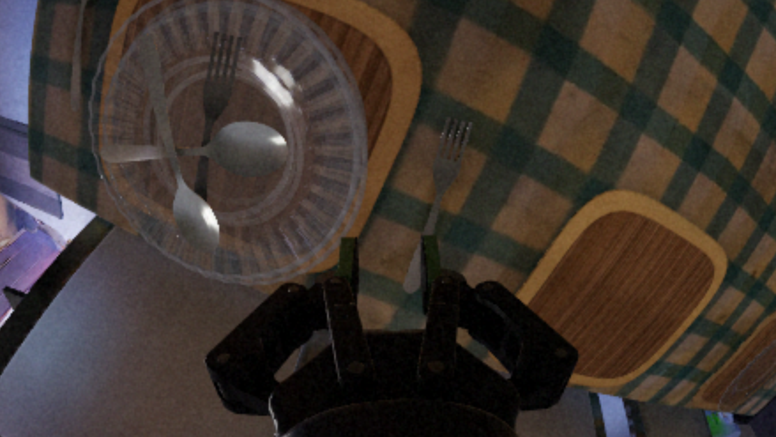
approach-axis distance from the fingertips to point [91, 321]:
0.03 meters.
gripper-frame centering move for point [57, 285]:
Left: 0.34 meters and down: 0.08 meters.
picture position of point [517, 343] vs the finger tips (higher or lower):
Lower.
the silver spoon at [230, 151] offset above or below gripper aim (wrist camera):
Up: 0.05 meters.
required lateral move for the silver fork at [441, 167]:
Right.
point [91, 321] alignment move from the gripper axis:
Left: 0.28 meters and down: 0.10 meters.
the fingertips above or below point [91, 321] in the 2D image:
Above.
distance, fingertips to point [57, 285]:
0.35 meters.
